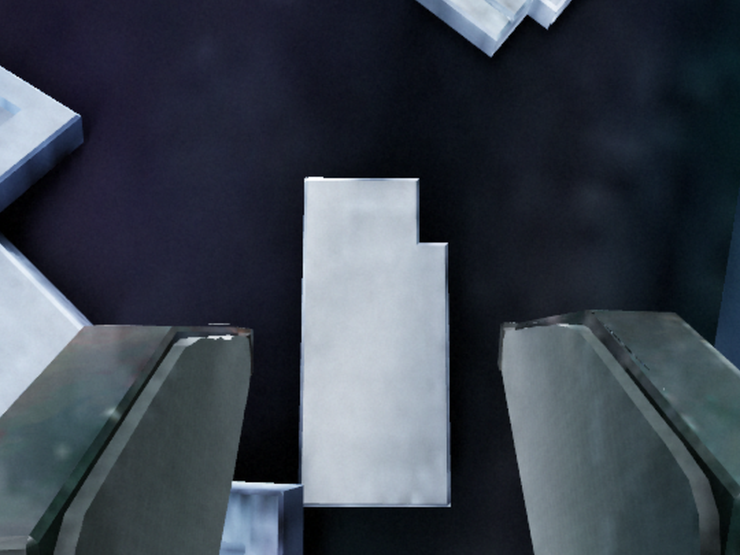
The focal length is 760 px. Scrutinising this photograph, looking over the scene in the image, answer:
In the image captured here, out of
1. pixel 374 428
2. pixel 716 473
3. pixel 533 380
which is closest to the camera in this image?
pixel 716 473

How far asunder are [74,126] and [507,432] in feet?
0.23

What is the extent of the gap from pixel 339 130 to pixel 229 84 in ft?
0.06

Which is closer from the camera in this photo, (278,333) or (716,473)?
(716,473)

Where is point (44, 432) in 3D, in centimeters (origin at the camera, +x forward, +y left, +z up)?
(4.3, 1.8, -0.9)

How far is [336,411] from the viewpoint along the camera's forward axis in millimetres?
95

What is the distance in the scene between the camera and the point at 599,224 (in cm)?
10.5

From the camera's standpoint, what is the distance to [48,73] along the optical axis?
0.11 metres

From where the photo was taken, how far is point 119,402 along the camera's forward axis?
47 mm

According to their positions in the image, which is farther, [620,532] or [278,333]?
[278,333]

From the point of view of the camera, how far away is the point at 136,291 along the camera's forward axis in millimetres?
104

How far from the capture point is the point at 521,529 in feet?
0.33

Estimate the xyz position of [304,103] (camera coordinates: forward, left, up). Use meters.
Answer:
(0.107, 0.009, 0.025)

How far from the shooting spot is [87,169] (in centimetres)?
10.6

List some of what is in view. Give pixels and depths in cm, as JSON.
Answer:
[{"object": "light grey notched block", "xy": [384, 381], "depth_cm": 9.6}]

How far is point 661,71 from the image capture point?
10.8 cm

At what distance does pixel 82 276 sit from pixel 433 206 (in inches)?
1.93
